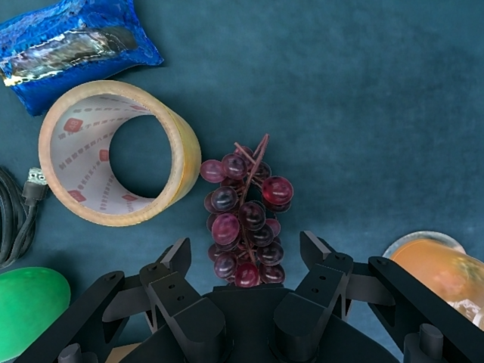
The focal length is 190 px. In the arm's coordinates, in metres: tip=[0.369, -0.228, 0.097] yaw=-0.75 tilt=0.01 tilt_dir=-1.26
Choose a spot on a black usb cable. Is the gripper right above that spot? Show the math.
Black usb cable: at (32, 184)
Spot straight below the gripper: (244, 239)
Offset right in the image ≈ -0.180 m
Offset up in the image ≈ 0.055 m
Image right, in the arm's axes = (cos(yaw), sin(yaw)) = (cos(-0.75), sin(-0.75)) = (0.732, -0.682)
Image up, in the arm's axes = (-sin(yaw), cos(yaw)) = (0.682, 0.732)
Move = offset right × image right + offset up × image up = -0.180 × (0.732, -0.682) + 0.055 × (0.682, 0.732) = (-0.094, 0.163) m
Target = tip + move = (0.369, -0.228) + (-0.094, 0.163) = (0.275, -0.065) m
Distance to move = √((-0.094)² + 0.163²) = 0.188 m
Lined up (within 0.02 m)? 0.188 ≥ 0.02, so no
